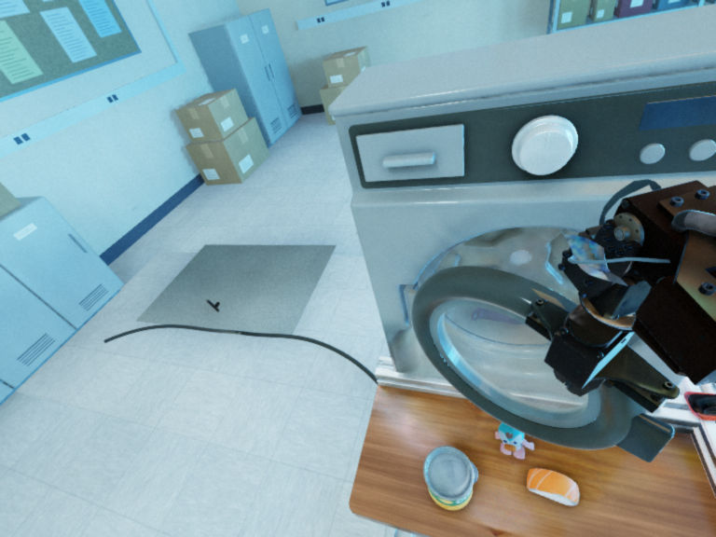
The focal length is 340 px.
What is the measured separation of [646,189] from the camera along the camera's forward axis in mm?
293

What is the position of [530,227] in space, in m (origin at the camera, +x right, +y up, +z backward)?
(0.233, 0.055, -0.467)

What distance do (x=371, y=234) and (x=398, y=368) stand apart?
0.289 meters

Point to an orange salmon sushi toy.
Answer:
(538,479)

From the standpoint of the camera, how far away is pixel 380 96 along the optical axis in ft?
1.054

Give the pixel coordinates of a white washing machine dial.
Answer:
(547,144)

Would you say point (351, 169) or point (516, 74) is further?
point (351, 169)

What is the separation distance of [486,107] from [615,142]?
10.8 centimetres

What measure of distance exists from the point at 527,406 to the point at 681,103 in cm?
33.5

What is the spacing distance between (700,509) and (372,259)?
0.505 meters

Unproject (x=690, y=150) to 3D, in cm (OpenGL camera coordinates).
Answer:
(26.1, 9.3, -27.1)

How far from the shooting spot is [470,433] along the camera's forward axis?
543 mm

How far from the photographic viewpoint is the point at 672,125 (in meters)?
0.264

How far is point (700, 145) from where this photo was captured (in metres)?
0.266

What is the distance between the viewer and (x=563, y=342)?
0.215 metres

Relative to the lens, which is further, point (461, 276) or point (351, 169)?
point (351, 169)

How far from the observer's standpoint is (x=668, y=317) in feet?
0.447

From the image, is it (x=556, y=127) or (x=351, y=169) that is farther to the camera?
(x=351, y=169)

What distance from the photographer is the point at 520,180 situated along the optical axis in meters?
0.327
